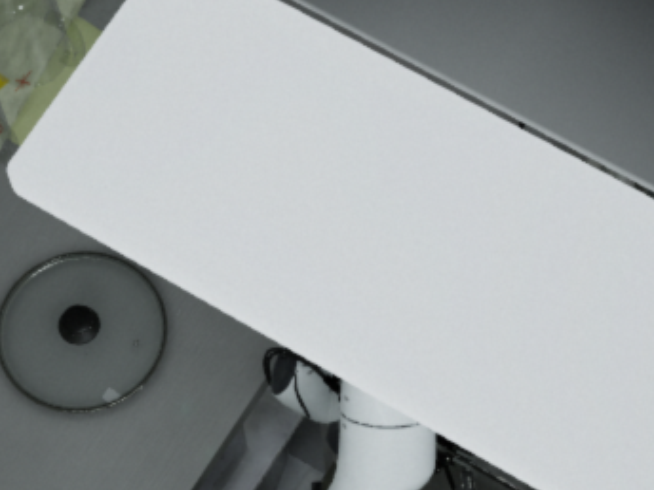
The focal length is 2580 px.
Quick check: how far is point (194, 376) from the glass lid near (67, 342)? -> 0.18 m
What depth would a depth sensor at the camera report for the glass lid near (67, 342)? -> 3.54 m
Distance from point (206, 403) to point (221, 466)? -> 0.31 m
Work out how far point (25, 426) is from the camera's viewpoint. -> 3.53 m
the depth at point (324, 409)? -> 3.38 m
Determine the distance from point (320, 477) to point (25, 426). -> 0.90 m
